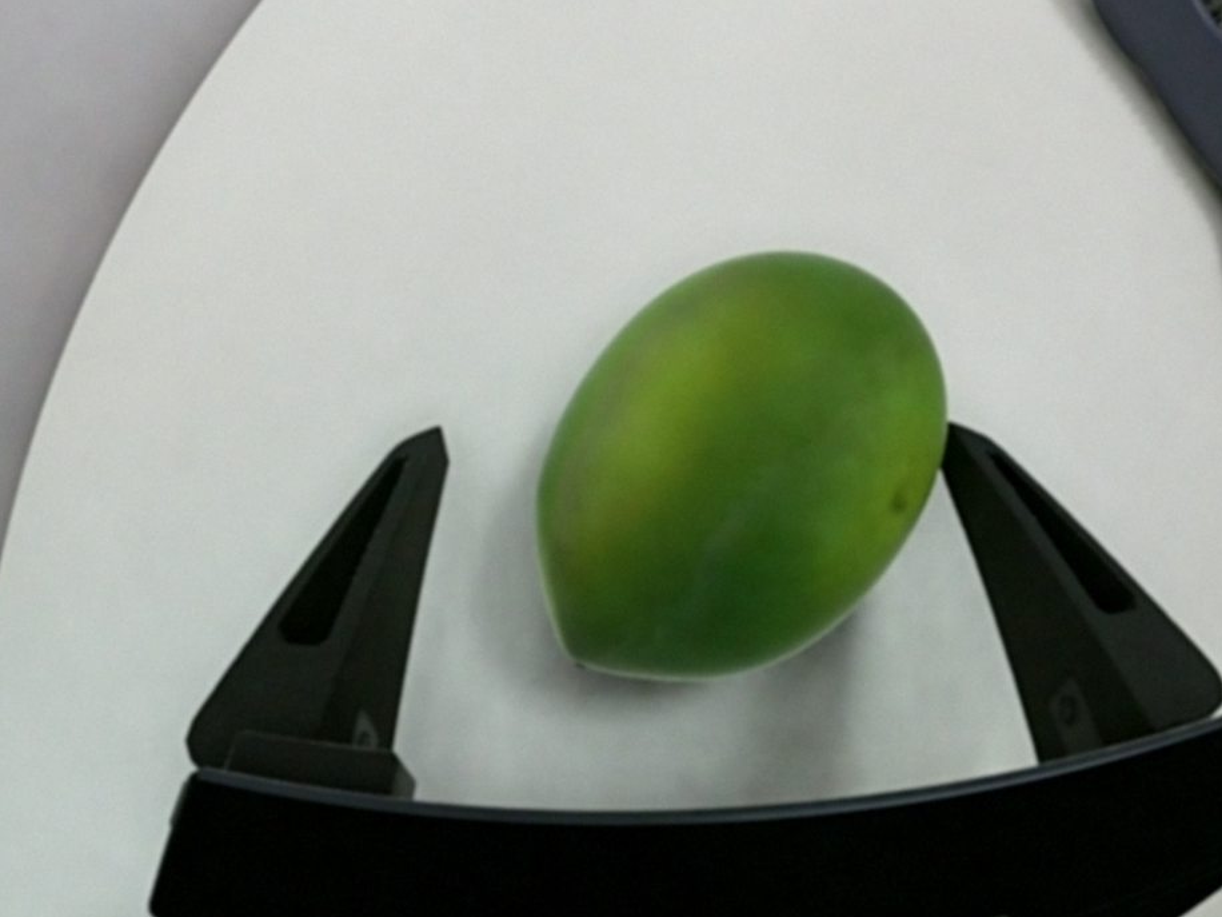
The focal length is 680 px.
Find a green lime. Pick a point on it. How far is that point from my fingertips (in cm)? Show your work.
Where the fingertips would meet: at (702, 448), depth ≈ 12.3 cm
Green lime: at (723, 546), depth ≈ 9.0 cm
Ahead = object depth − fingertip depth = 9.0 − 12.3 = -3.3 cm
Right of the fingertips ≈ 0.0 cm
Down from the fingertips ≈ 1.3 cm
Distance = √(ahead² + right² + down²) = √((-3.3)² + 0.0² + 1.3²) = 3.5 cm
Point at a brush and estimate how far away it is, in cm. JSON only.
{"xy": [1209, 112], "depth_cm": 16.7}
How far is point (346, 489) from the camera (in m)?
0.152
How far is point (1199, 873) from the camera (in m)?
0.037
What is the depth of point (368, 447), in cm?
15.4
